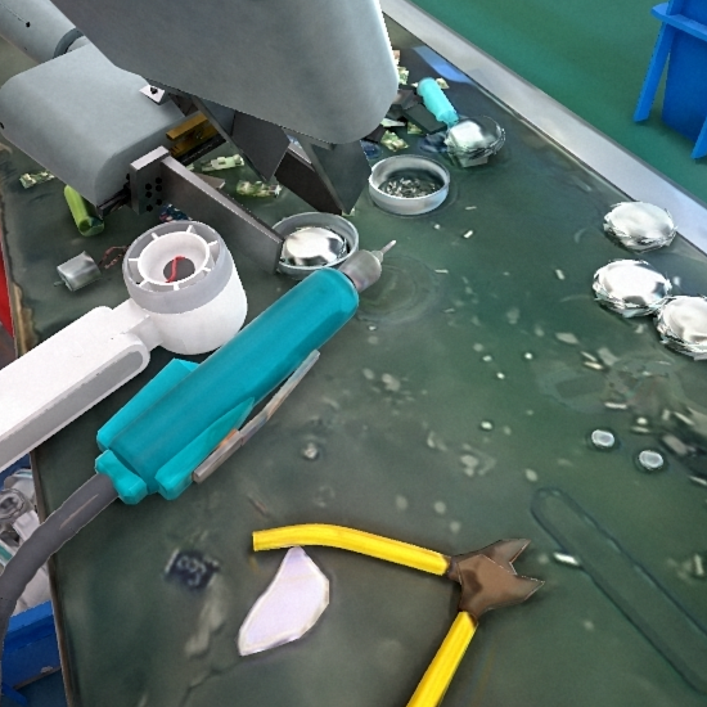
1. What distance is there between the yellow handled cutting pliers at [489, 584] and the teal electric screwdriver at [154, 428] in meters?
Approx. 0.160 m.
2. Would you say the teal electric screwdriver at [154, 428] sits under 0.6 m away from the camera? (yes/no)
Yes.
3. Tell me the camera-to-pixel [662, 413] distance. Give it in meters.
Approx. 0.328 m.
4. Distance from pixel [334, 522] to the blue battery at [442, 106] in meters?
Approx. 0.366 m.
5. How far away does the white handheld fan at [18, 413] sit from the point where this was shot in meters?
Approx. 0.306 m.
